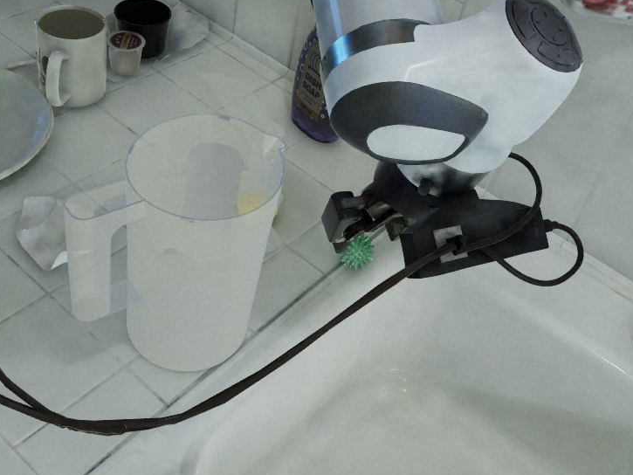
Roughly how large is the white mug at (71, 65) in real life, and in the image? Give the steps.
Actual span ≈ 12.7 cm
Opposite edges: (71, 5), (71, 107)
Span in pixels = 107 − 5 = 102 px
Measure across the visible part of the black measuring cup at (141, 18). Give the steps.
Actual span ≈ 7.1 cm
Opposite edges: (115, 16), (169, 22)
Span in pixels = √((169 − 115)² + (22 − 16)²) = 54 px
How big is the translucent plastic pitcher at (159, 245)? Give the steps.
Actual span ≈ 21.8 cm
Opposite edges: (135, 346), (192, 113)
Span in pixels = √((192 − 135)² + (346 − 113)²) = 240 px
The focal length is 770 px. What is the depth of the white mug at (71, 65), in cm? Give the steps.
Distance from the camera = focal length × actual span ÷ span in pixels = 770 × 12.7 ÷ 102 = 95.9 cm
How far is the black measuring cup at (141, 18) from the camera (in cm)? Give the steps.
Distance from the camera = focal length × actual span ÷ span in pixels = 770 × 7.1 ÷ 54 = 101.2 cm
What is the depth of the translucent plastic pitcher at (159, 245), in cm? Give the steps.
Distance from the camera = focal length × actual span ÷ span in pixels = 770 × 21.8 ÷ 240 = 69.9 cm
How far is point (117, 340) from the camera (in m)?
0.716
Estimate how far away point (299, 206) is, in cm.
90.3
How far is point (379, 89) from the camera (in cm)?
50.9
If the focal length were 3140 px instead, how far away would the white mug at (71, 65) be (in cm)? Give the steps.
Distance from the camera = focal length × actual span ÷ span in pixels = 3140 × 12.7 ÷ 102 = 391.0 cm
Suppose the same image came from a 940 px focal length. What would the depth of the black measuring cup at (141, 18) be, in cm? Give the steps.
Distance from the camera = focal length × actual span ÷ span in pixels = 940 × 7.1 ÷ 54 = 123.6 cm
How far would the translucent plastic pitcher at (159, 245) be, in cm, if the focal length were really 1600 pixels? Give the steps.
Distance from the camera = focal length × actual span ÷ span in pixels = 1600 × 21.8 ÷ 240 = 145.3 cm
